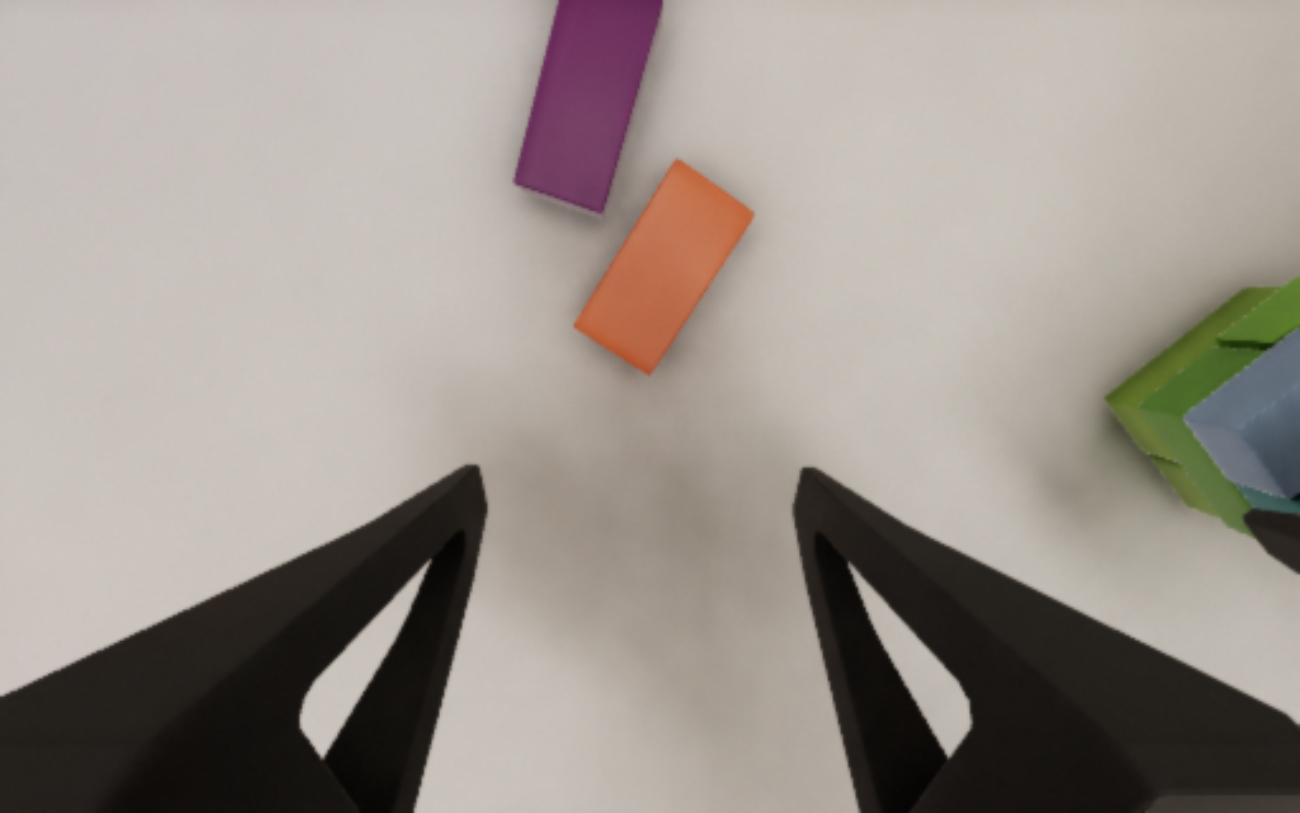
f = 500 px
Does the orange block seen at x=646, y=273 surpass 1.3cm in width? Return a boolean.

true

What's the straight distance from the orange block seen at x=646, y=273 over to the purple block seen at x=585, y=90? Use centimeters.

5.3cm

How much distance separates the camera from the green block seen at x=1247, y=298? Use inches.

6.5in

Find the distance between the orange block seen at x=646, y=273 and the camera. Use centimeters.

15.2cm

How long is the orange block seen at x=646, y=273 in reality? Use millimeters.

57mm

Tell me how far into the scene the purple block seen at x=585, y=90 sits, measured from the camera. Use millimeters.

142mm

